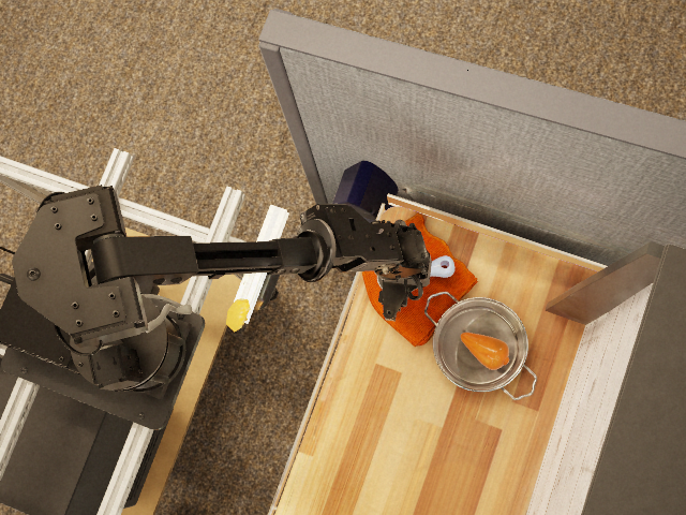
how far between the spot at pixel 457,368 and the carrot @ 492,347
Answer in a sentence. Answer: I'd say 51 millimetres.
Could you tell me how far apart the spot at pixel 398,230 and the silver metal pot @ 452,362 really are? Tell me briefly. Answer: Somewhere around 206 millimetres.
Tell me how far into the scene the spot at pixel 457,368 sits, measured from the camera. Tell me briefly. Answer: Depth: 912 millimetres.
What's the extra depth of the spot at pixel 588,53 beyond the spot at pixel 432,131? Answer in a sentence. Answer: The spot at pixel 588,53 is 715 millimetres farther back.
Kindly provide the distance between the spot at pixel 4,15 and the spot at pixel 432,131. Answer in a sentence. Answer: They're about 1175 millimetres apart.
Range to the carrot @ 492,347? Answer in a sentence. Answer: Its depth is about 882 millimetres.
I want the depth gap: how far behind the silver metal pot @ 452,362 is the spot at pixel 4,15? Tell me briefly. Answer: Close to 733 millimetres.
